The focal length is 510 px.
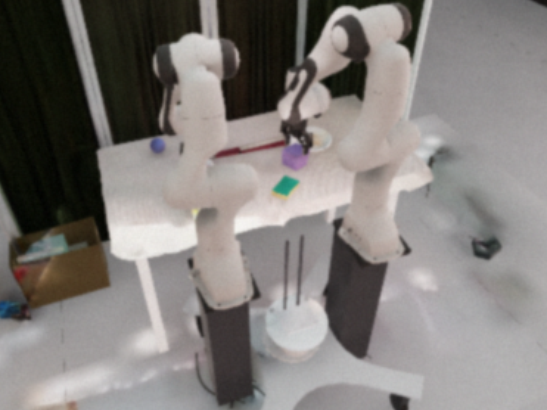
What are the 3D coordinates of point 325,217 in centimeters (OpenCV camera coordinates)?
(27.5, 6.7, 276.6)

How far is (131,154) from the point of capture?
2.015 m

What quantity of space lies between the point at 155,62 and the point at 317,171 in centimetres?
85.0

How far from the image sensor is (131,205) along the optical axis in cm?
179.6

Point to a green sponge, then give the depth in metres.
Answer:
[283, 185], 1.841 metres

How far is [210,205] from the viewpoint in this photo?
1331 mm

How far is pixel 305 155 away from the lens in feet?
6.335

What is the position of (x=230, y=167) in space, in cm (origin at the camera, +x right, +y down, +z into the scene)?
(-11.1, -9.8, 132.5)

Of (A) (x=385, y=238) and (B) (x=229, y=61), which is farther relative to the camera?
(A) (x=385, y=238)

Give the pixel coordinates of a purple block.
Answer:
(292,151)

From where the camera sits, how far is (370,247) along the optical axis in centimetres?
159.2

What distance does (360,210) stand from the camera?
1.596 metres

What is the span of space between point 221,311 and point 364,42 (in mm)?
904

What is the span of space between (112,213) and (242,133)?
0.648 metres

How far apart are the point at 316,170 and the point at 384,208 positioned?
0.414 metres

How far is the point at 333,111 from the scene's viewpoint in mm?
2238

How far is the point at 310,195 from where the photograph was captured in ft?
6.041

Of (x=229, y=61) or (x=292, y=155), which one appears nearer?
(x=229, y=61)

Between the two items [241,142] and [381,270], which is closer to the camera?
[381,270]
